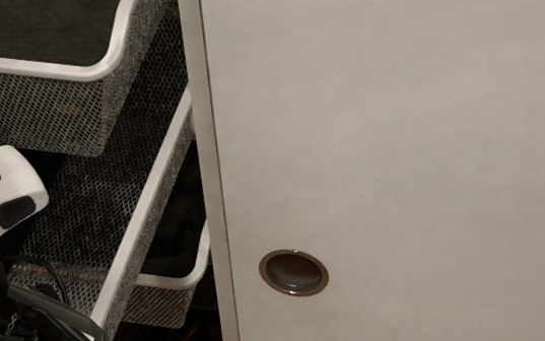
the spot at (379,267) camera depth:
107.3cm
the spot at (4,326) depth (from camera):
90.3cm
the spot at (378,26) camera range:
89.1cm
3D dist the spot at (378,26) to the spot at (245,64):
11.1cm
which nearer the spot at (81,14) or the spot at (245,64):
the spot at (245,64)
